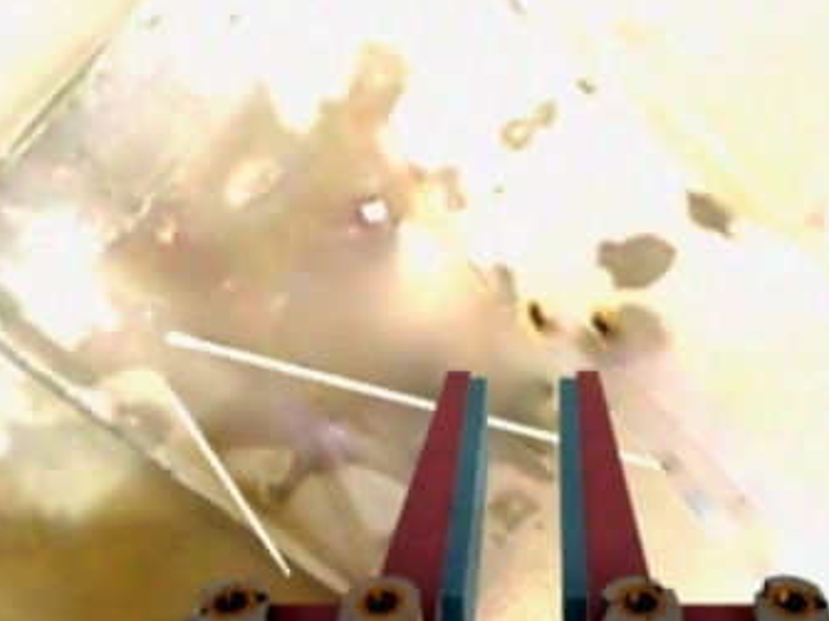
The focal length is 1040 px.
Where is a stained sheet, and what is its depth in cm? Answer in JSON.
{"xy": [463, 211], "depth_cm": 21.8}
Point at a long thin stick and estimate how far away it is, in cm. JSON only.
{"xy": [184, 342], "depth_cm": 22.2}
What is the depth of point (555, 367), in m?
0.233
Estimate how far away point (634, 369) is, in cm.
23.4
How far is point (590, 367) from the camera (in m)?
0.233
